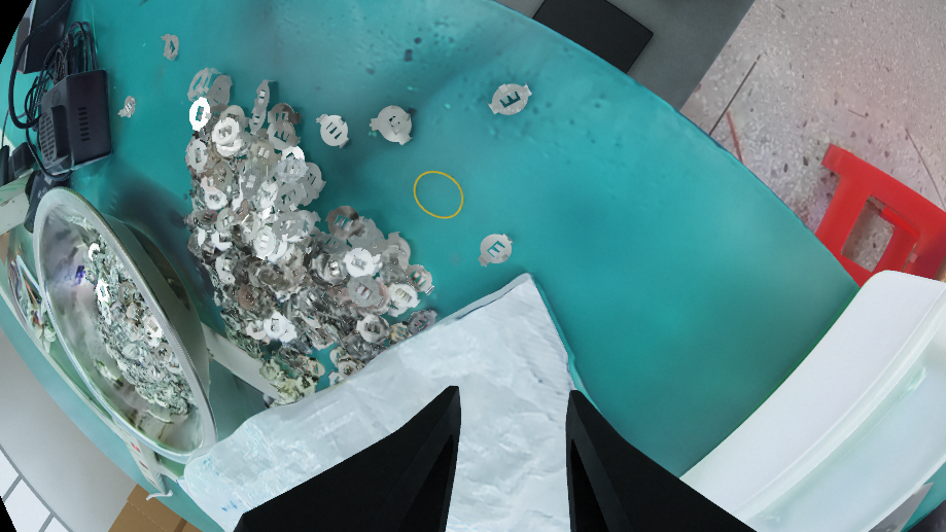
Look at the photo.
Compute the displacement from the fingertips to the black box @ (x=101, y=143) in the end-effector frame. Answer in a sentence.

Go 13.7 in left, 4.4 in up and 4.1 in forward.

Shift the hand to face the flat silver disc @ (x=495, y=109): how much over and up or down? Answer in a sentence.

I'd say 0.5 in left and 3.3 in up.

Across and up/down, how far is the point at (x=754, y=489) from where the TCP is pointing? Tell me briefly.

6.6 in right and 5.6 in down, roughly.

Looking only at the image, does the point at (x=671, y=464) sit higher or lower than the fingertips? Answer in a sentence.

In the image, the point at (x=671, y=464) appears lower than the fingertips.

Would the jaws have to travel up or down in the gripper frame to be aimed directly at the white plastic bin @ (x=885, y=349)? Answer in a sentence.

In gripper coordinates, the vertical direction toward the white plastic bin @ (x=885, y=349) is down.

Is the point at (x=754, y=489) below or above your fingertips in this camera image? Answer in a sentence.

In the camera image, the point at (x=754, y=489) is below the fingertips.

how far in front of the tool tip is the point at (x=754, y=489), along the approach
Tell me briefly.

1.9 in from the fingertips.

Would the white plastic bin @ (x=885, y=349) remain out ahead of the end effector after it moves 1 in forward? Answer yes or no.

yes

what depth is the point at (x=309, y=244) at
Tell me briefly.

8.3 in.

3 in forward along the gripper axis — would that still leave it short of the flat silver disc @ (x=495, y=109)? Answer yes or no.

yes

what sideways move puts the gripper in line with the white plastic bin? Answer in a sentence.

It comes to 9.1 in right.

